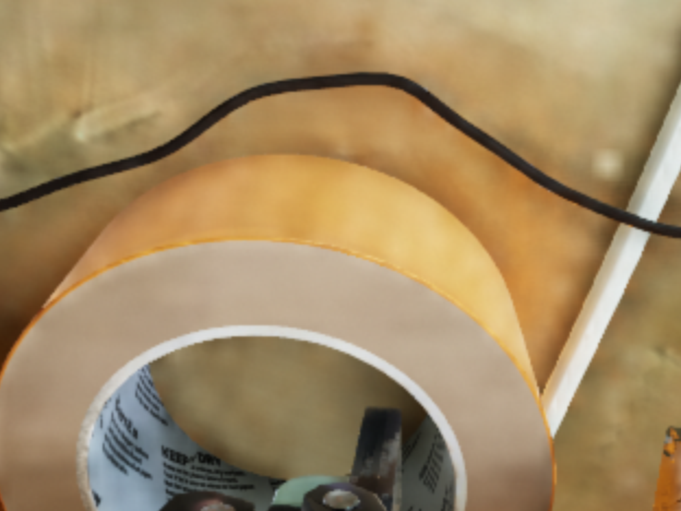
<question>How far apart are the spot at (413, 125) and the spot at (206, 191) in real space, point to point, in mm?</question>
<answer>48 millimetres or so.</answer>
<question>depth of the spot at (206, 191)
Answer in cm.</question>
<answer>The spot at (206, 191) sits about 17.2 centimetres away.</answer>
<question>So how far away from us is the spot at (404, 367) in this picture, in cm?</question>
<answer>It's about 15.6 centimetres away.</answer>
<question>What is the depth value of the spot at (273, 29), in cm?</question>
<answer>Maybe 17.9 centimetres.</answer>
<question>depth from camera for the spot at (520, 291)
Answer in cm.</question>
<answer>It's about 20.2 centimetres away.</answer>
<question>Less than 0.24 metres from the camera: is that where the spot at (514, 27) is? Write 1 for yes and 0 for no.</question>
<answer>1</answer>
